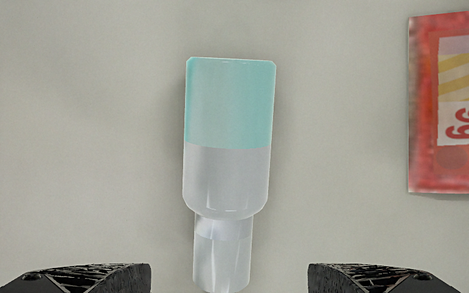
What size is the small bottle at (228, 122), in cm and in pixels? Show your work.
True size: about 7.9 cm
Edge pixels: (223, 240), (231, 58)
Apparent size = sqrt((231 - 223)^2 + (240 - 58)^2) = 182 px
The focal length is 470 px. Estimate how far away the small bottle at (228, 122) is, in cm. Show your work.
Depth = focal length * true size / apparent size = 470 * 7.9 / 182 = 20.4 cm
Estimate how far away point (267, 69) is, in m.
0.195
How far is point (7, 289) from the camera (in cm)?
12.0
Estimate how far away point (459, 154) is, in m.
0.224
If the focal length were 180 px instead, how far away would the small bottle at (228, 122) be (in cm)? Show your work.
Depth = focal length * true size / apparent size = 180 * 7.9 / 182 = 7.8 cm
